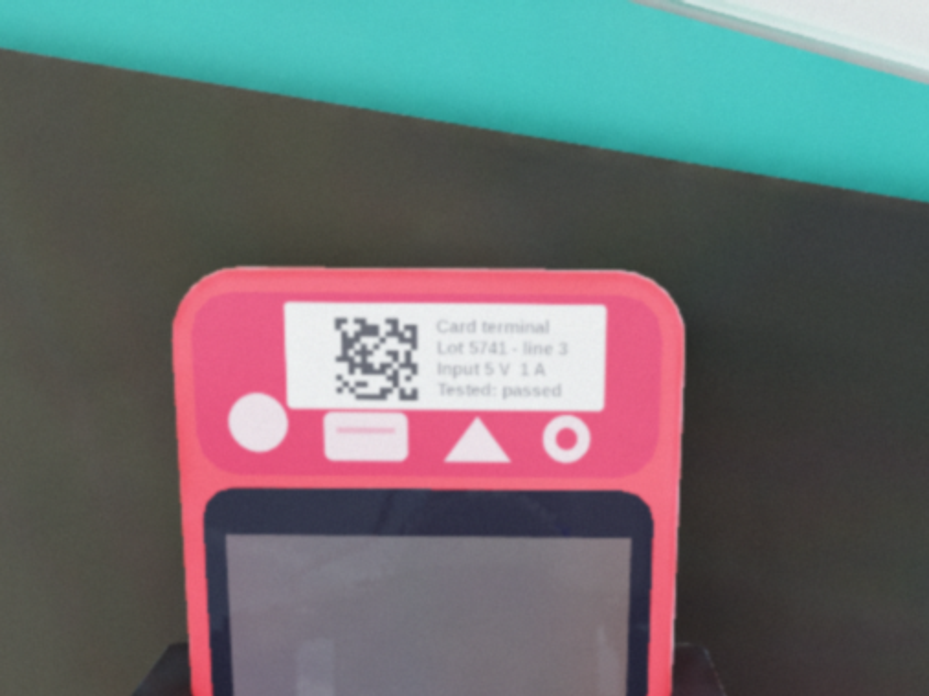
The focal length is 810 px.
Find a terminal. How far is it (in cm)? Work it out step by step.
Location: (399, 515)
Endpoints: (185, 573), (675, 573)
Size in pixels = 675 - 185 = 490 px
Physical size ~ 6.1 cm
Distance = focal length * physical size / size in pixels = 810 * 6.1 / 490 = 10.1 cm
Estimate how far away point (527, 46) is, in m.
0.15
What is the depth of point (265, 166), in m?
0.15
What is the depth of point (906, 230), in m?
0.15
